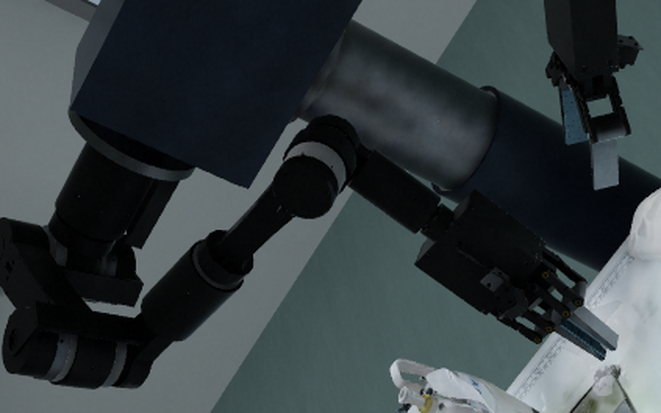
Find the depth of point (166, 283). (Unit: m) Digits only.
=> 1.24
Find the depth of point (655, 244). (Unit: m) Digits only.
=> 1.22
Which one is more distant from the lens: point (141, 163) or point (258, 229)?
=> point (141, 163)
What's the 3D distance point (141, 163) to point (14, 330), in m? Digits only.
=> 0.25
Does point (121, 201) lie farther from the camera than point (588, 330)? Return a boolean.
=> True
